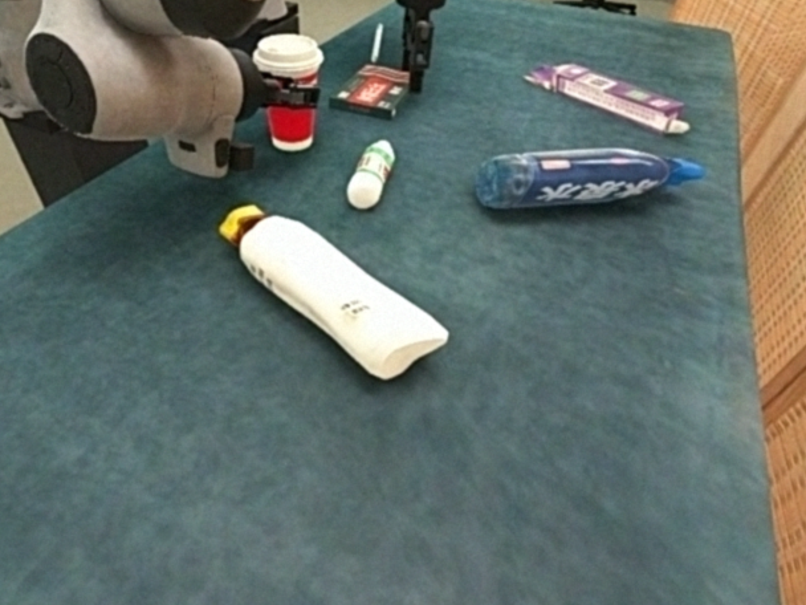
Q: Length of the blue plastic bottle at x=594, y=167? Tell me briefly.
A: That's around 0.218m.
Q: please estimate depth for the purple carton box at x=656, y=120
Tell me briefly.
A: The depth is 0.755m.
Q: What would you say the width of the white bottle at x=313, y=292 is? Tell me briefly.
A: Just about 0.062m.
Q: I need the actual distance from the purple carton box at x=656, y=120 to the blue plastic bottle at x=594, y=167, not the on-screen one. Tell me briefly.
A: Just about 0.304m.
